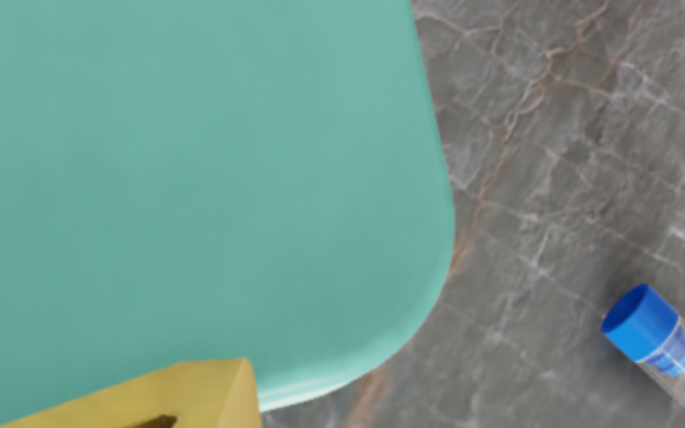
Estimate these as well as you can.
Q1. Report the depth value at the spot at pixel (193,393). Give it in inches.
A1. 3.9in

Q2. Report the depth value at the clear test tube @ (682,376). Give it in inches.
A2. 12.2in

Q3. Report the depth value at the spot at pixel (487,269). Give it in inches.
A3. 12.6in

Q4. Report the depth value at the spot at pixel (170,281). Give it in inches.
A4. 6.1in

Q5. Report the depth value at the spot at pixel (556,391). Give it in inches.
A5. 12.6in

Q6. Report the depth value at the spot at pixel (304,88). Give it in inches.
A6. 6.2in

